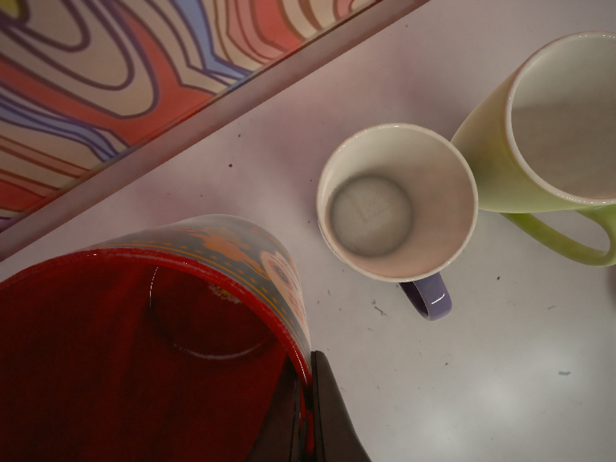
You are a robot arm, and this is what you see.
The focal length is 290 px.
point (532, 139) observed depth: 21.1 centimetres
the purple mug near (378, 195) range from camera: 23.4 centimetres
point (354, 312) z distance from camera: 23.8 centimetres
